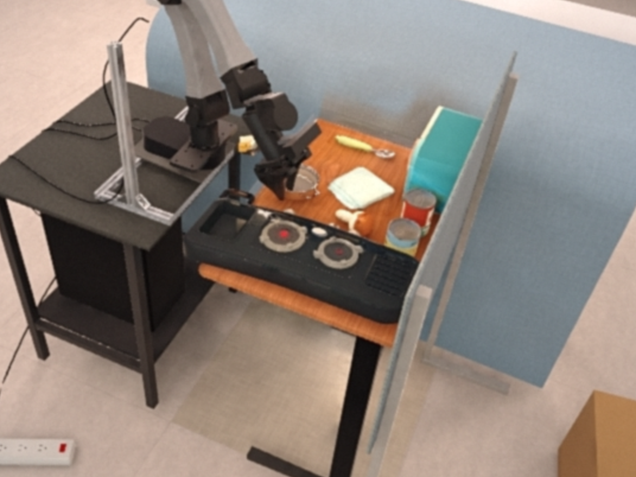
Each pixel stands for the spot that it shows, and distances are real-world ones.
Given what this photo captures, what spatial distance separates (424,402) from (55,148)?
118.4cm

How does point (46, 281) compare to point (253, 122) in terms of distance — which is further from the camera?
point (46, 281)

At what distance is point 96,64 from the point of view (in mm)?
3111

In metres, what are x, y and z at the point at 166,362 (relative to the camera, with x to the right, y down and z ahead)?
(-0.431, 0.353, 1.987)

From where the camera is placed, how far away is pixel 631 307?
2.300m

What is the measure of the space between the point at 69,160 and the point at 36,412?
70.2cm

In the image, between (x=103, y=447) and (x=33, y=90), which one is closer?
(x=103, y=447)

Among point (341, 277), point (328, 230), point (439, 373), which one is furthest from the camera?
point (439, 373)

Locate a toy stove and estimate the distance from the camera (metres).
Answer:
(282,237), 1.346 metres

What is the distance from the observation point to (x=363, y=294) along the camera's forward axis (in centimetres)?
125.9

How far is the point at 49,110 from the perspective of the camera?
2823 mm

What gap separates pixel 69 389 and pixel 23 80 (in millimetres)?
1643

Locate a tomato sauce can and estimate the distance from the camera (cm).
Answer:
[413,211], 140.1 cm

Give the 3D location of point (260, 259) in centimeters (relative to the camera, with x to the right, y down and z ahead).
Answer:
(-10.8, 3.9, 130.3)

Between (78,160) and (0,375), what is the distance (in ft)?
2.330

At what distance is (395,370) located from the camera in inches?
42.20

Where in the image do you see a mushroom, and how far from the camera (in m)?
[358,223], 1.405 m

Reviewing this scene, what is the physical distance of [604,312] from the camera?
7.460ft

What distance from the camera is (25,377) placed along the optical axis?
6.269ft

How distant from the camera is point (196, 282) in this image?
197.8 cm
